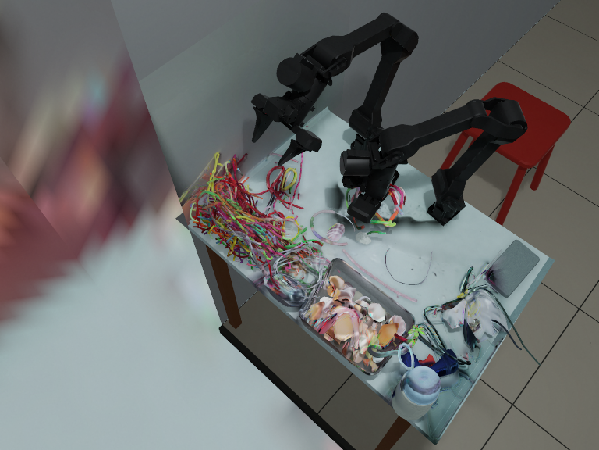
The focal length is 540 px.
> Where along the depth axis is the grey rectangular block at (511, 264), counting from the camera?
approximately 1.38 metres
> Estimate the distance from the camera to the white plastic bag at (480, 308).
approximately 1.31 metres
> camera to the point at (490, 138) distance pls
approximately 1.19 metres
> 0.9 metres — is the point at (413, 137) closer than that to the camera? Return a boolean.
false
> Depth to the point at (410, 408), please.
approximately 1.11 metres
